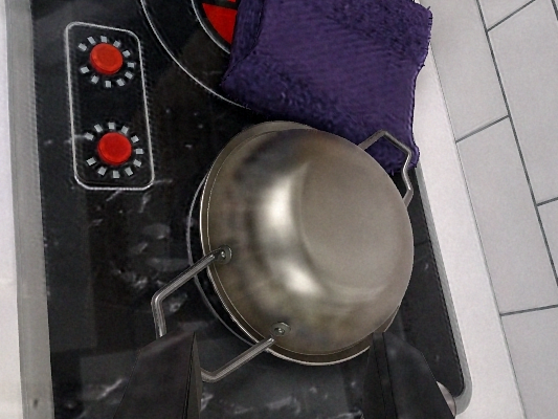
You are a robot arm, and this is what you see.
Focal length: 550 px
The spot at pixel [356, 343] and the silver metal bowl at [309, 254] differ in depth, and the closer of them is the silver metal bowl at [309, 254].
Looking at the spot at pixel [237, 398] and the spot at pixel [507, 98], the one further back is the spot at pixel [507, 98].
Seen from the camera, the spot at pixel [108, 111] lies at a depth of 8.1in.
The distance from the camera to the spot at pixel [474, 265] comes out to 11.6in.
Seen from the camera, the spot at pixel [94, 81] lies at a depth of 8.1in.
